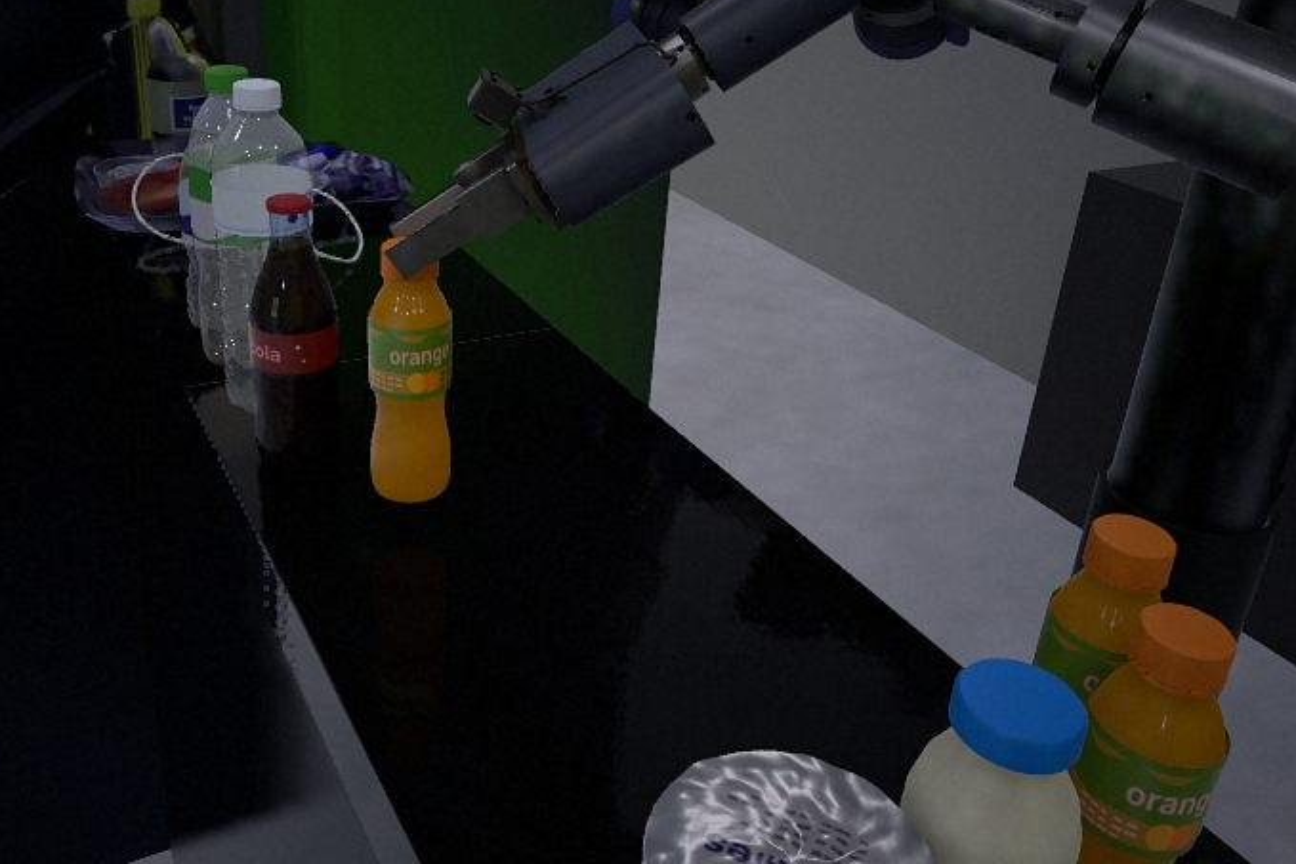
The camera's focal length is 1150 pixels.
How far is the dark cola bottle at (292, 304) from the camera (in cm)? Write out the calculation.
Physical size: about 17.2 cm
Opposite edges: (291, 215), (296, 471)
Size in the image = sqrt((296 - 291)^2 + (471 - 215)^2) = 256 px
Depth = focal length * physical size / size in the image = 1150 * 17.2 / 256 = 77.3 cm
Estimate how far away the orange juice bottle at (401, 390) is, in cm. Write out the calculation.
Physical size: about 4.1 cm
Opposite edges: (374, 390), (446, 390)
Size in the image = 446 - 374 = 72 px
Depth = focal length * physical size / size in the image = 1150 * 4.1 / 72 = 65.5 cm
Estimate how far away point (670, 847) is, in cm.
37.1
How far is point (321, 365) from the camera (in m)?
0.74
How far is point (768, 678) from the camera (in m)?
0.61
